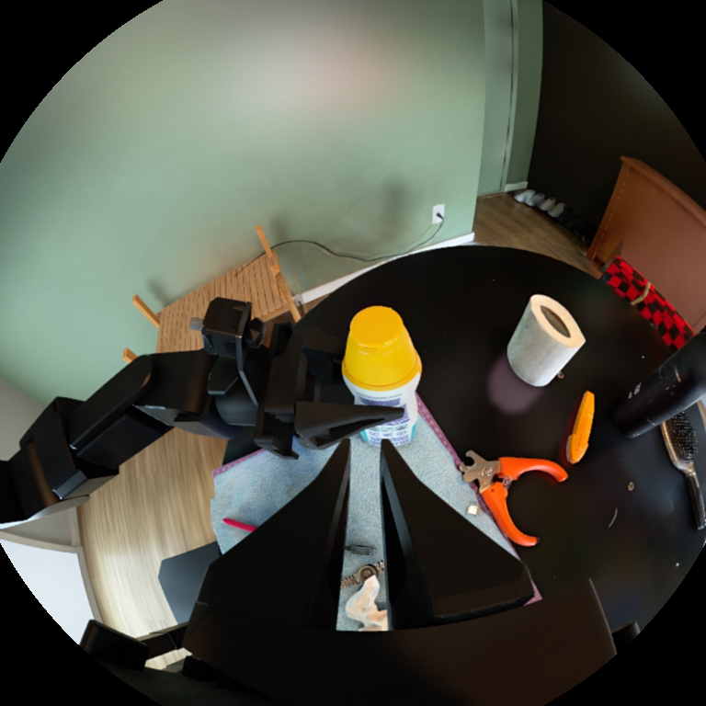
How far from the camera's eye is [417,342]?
39.2 cm

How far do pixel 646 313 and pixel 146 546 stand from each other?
6.713 ft

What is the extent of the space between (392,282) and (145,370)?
390 millimetres

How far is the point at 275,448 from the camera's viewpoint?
0.179 meters

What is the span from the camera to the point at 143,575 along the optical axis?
77.4cm

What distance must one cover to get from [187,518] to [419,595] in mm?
1398

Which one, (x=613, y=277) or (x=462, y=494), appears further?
(x=613, y=277)

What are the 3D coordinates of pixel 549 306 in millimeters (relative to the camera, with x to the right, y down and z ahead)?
(238, -56, 273)

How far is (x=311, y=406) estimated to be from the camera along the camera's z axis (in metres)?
0.179

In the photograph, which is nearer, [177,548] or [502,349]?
[502,349]

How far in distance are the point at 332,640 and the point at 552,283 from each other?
57.4cm

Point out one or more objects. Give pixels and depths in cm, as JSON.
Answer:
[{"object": "black flask", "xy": [632, 405], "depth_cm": 23.1}, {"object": "white toilet paper roll", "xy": [541, 331], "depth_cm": 26.0}, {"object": "orange-handled clippers", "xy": [494, 500], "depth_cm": 24.9}, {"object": "purple cutting mat", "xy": [438, 431], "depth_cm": 31.7}]

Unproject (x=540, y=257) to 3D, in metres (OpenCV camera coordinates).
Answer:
(0.387, -0.197, 0.457)

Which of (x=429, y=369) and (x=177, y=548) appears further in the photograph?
(x=177, y=548)

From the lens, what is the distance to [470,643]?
0.021 meters

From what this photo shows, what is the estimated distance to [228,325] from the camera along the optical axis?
0.134 meters

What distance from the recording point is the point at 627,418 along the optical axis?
0.789 feet

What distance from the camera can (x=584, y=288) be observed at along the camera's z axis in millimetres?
403
